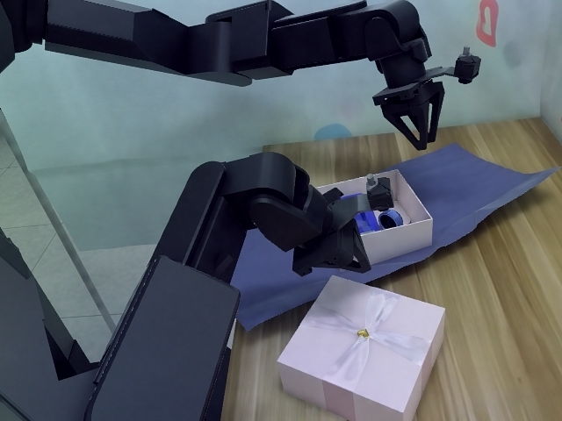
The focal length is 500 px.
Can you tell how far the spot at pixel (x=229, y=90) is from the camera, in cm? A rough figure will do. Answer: 108 centimetres.
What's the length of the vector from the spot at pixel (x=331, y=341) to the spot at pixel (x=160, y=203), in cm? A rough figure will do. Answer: 82 centimetres.
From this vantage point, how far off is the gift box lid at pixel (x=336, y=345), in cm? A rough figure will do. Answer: 60 centimetres.
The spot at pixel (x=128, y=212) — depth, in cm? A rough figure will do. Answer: 134 centimetres.
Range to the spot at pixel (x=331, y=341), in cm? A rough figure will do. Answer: 61 centimetres.
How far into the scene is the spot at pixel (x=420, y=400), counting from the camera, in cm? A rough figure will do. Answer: 60 centimetres.
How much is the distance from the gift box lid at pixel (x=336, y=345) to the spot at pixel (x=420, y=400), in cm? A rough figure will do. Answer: 12 centimetres.
